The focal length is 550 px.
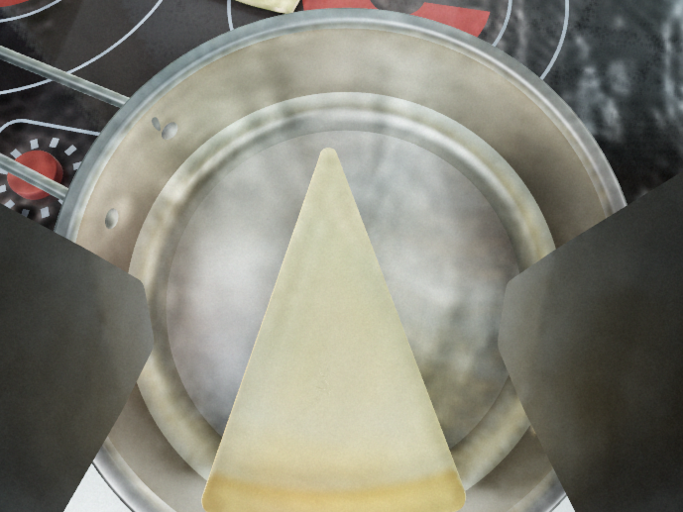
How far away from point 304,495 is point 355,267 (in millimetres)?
32

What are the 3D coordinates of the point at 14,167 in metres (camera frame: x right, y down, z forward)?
(-0.058, -0.016, 0.097)

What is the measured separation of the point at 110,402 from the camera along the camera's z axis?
70 mm

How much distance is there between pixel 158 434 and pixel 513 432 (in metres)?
0.068

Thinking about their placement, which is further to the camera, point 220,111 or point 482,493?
point 220,111

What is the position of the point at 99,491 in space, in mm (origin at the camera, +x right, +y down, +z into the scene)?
(-50, 48, 114)

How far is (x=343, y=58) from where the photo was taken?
0.112 meters

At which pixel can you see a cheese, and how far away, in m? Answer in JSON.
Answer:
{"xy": [364, 429], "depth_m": 0.076}

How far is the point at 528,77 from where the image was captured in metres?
0.098

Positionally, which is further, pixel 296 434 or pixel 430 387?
pixel 430 387

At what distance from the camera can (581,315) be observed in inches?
2.25

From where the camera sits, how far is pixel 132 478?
0.083 metres

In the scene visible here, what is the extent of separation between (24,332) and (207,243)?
0.230 feet

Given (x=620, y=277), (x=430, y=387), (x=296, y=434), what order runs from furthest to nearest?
(x=430, y=387)
(x=296, y=434)
(x=620, y=277)

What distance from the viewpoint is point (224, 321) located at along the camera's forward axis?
117 mm

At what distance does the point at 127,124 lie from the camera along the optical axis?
0.322 ft

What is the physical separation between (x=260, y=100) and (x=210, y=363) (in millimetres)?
57

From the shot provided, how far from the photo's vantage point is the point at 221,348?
11.5 cm
